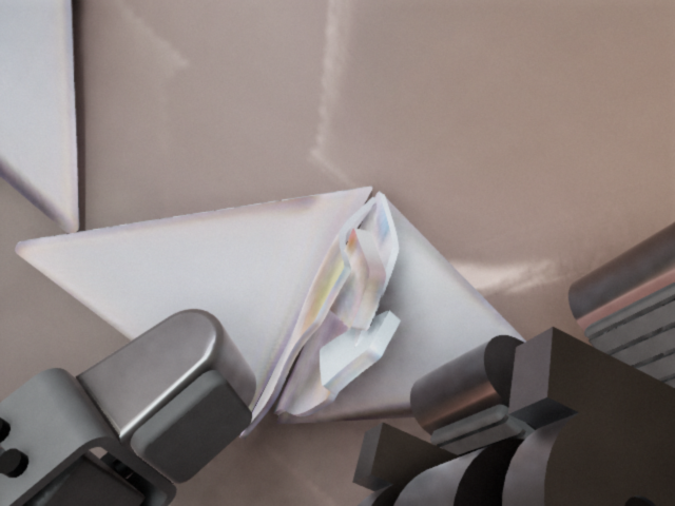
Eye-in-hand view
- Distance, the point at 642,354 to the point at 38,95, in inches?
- 5.0 in
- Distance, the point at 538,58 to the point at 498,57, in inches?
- 0.3 in
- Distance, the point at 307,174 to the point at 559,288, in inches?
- 2.7 in
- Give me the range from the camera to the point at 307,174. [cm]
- 14.8 cm
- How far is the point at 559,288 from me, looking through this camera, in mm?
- 160 mm
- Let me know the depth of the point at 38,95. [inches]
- 5.4 in
